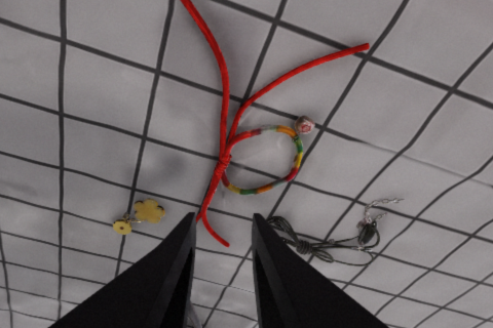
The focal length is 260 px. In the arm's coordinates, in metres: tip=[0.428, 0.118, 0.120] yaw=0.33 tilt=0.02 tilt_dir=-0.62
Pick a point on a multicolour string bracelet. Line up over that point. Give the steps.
Multicolour string bracelet: at (300, 125)
Going straight down, the gripper lands at: (224, 167)
Gap right in the image ≈ 0.041 m
Gap up in the image ≈ 0.027 m
Image right, in the arm's axes = (cos(yaw), sin(yaw)) = (cos(0.33), sin(0.33)) = (0.946, 0.324)
Image up, in the arm's axes = (-sin(yaw), cos(yaw)) = (-0.324, 0.946)
Move = gap right × image right + gap up × image up = 0.041 × (0.946, 0.324) + 0.027 × (-0.324, 0.946) = (0.030, 0.039) m
Goal = tip + move = (0.428, 0.118) + (0.030, 0.039) = (0.458, 0.157) m
Length of the move = √(0.030² + 0.039²) = 0.049 m
Lined up before the move (within 0.02 m)? 0.049 ≥ 0.02, so no
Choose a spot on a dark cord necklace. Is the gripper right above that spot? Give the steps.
Dark cord necklace: at (301, 248)
Going straight down, the gripper lands at: (224, 167)
Gap right in the image ≈ 0.055 m
Gap up in the image ≈ -0.063 m
Image right, in the arm's axes = (cos(yaw), sin(yaw)) = (cos(0.33), sin(0.33)) = (0.946, 0.324)
Image up, in the arm's axes = (-sin(yaw), cos(yaw)) = (-0.324, 0.946)
Move = gap right × image right + gap up × image up = 0.055 × (0.946, 0.324) + (-0.063) × (-0.324, 0.946) = (0.072, -0.042) m
Goal = tip + move = (0.428, 0.118) + (0.072, -0.042) = (0.500, 0.076) m
Length of the move = √(0.072² + (-0.042)²) = 0.083 m
Lined up (within 0.02 m)? 0.083 ≥ 0.02, so no
